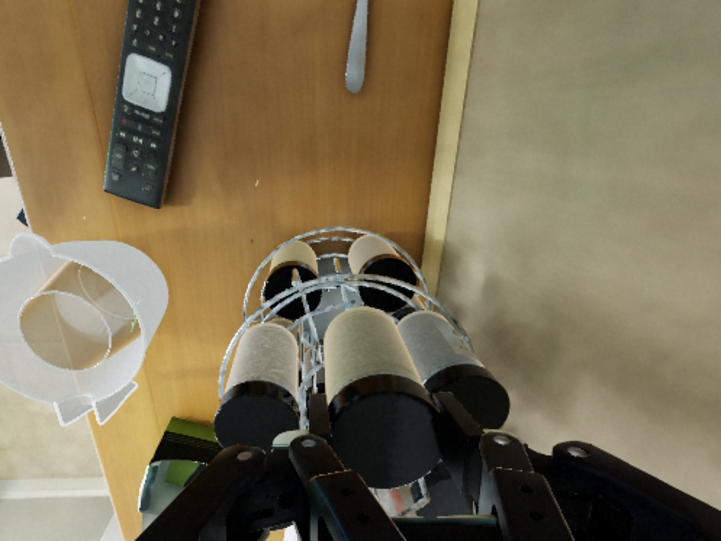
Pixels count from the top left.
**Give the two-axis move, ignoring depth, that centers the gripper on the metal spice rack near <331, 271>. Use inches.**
left 0.2; up 1.2

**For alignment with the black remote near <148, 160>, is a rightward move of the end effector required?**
no

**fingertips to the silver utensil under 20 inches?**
yes

